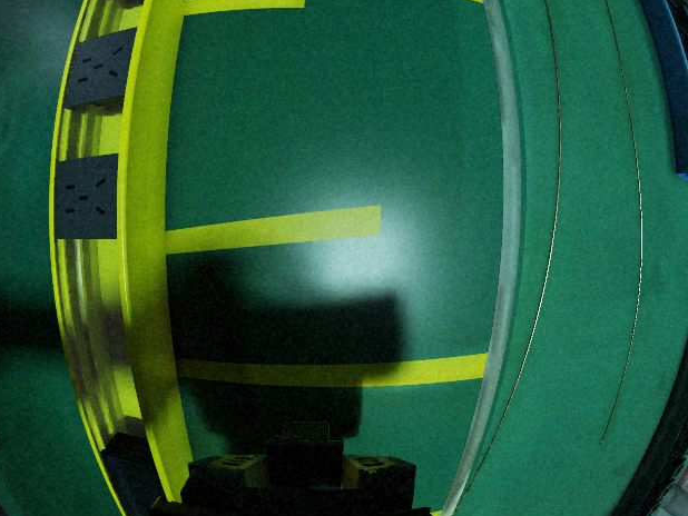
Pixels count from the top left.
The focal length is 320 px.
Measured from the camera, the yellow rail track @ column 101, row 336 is 7 inches away.
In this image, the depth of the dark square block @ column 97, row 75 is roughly 5 inches.
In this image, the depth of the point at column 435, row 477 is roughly 9 inches.
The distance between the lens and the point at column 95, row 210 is 5 inches.
